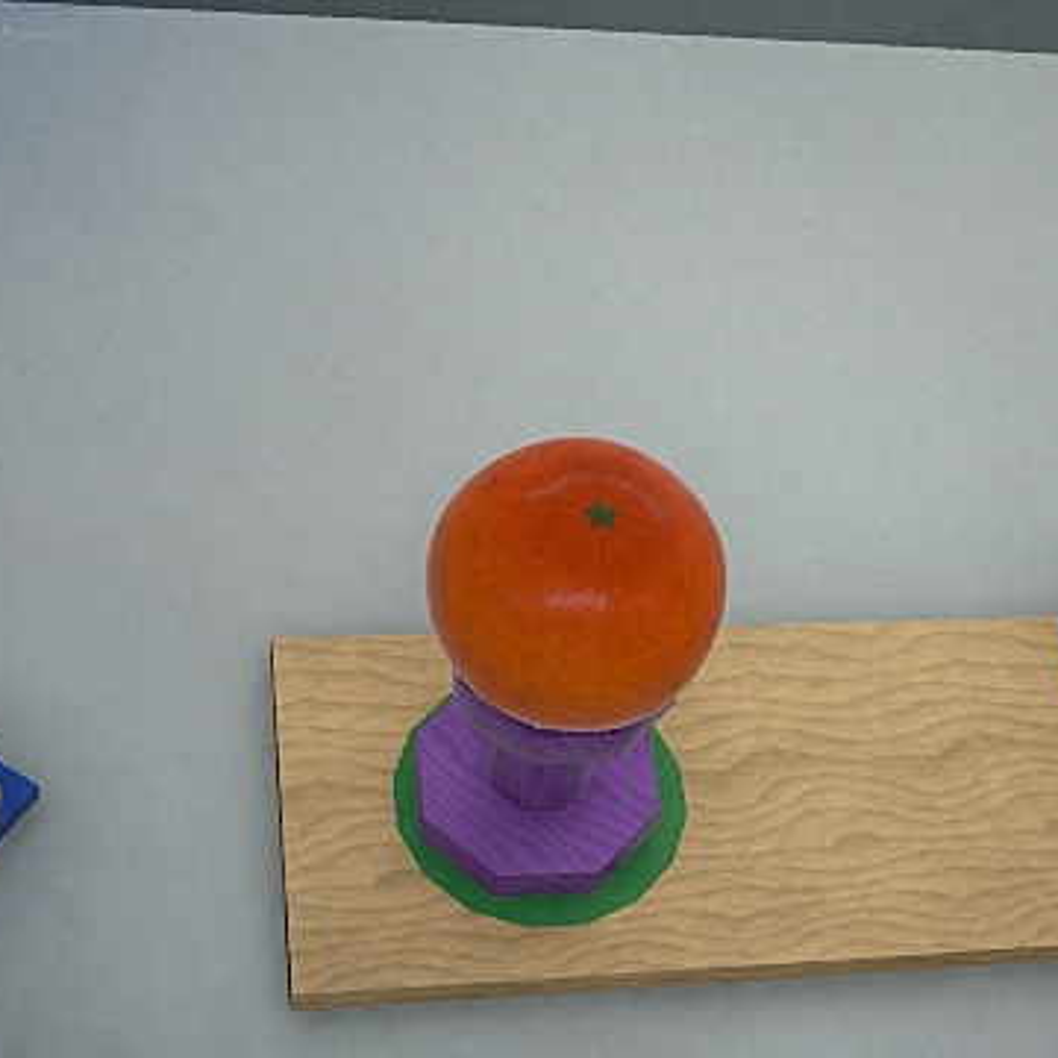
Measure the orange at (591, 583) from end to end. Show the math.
Actual size: about 7.1 cm
Edges: (426, 583), (725, 583)
Size in pixels = 725 - 426 = 299 px
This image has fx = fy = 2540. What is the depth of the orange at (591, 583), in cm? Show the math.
Distance = focal length * actual size / size in pixels = 2540 * 7.1 / 299 = 60.3 cm
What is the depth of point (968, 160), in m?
0.902
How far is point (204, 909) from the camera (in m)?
0.668
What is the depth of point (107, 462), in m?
0.746
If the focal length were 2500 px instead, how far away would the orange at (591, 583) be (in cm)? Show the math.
Distance = focal length * actual size / size in pixels = 2500 * 7.1 / 299 = 59.4 cm
